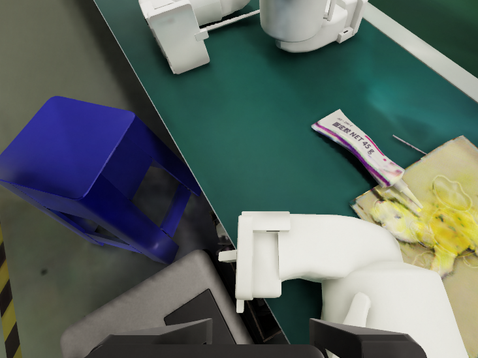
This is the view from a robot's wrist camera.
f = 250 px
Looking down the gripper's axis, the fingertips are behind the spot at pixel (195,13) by 22 centimetres.
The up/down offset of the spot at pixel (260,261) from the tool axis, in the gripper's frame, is 3 centimetres up.
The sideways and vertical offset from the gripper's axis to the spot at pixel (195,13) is 11 centimetres left and 37 centimetres up.
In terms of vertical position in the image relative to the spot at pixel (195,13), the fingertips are further down.
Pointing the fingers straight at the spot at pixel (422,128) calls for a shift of 22 centimetres right and 17 centimetres up.
